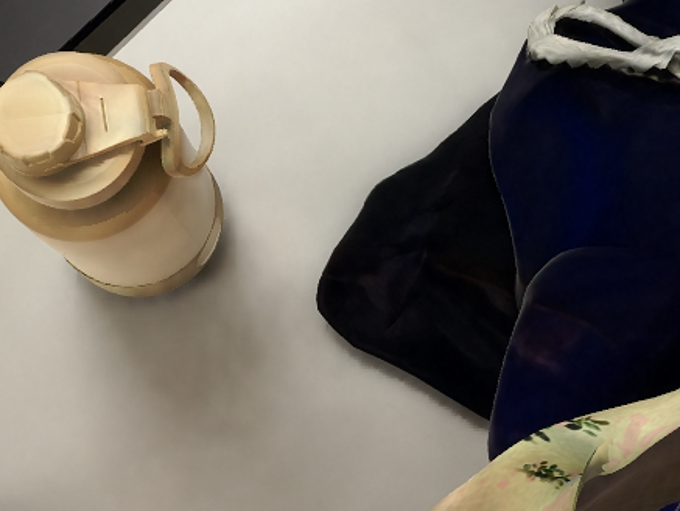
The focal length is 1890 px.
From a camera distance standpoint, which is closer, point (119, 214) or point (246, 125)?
point (119, 214)

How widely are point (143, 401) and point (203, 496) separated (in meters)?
0.063

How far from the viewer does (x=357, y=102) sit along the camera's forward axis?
1.089 meters

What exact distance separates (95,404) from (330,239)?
162 millimetres

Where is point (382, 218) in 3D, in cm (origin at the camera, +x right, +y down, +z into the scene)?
(2.3, -2.0, 104.6)

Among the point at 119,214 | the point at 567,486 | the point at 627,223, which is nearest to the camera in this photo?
the point at 567,486

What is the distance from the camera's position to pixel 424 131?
42.66 inches

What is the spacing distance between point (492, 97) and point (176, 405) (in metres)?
0.249

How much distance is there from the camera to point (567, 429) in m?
0.787

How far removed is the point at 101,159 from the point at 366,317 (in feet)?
0.781

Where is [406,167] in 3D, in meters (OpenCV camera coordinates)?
(0.038, -0.049, 1.059)

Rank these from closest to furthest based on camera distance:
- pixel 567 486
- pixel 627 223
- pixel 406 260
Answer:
pixel 567 486 → pixel 627 223 → pixel 406 260

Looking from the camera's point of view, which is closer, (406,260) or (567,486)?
(567,486)

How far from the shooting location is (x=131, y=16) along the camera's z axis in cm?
207.0

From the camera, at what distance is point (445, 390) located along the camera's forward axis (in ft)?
3.403

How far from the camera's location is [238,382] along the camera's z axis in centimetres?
106.6

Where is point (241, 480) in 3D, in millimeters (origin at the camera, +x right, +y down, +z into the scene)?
(-55, 126, 1057)

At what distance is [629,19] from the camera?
39.15 inches

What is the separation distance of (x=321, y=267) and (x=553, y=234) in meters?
0.161

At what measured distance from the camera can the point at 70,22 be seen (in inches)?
46.12

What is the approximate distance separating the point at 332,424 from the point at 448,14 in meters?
0.246

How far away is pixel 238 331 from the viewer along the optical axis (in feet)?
3.513
